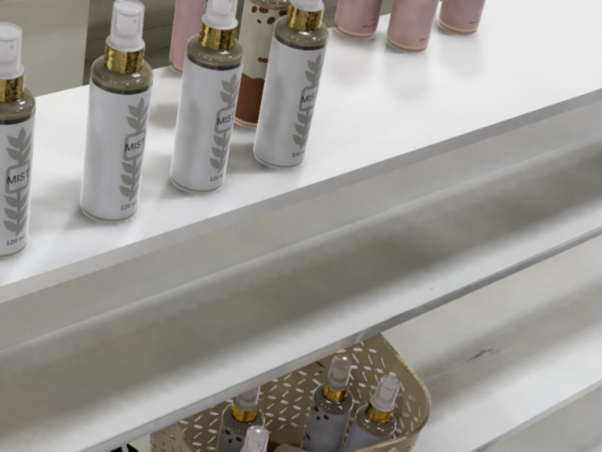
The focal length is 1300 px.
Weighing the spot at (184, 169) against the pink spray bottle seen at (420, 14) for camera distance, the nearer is the spot at (184, 169).
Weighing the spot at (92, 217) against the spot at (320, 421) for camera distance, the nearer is the spot at (92, 217).
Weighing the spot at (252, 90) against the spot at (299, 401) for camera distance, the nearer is the spot at (252, 90).
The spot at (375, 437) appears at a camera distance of 1.29 meters.
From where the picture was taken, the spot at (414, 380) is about 1.28 meters away.
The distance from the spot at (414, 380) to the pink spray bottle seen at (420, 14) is 0.36 meters.
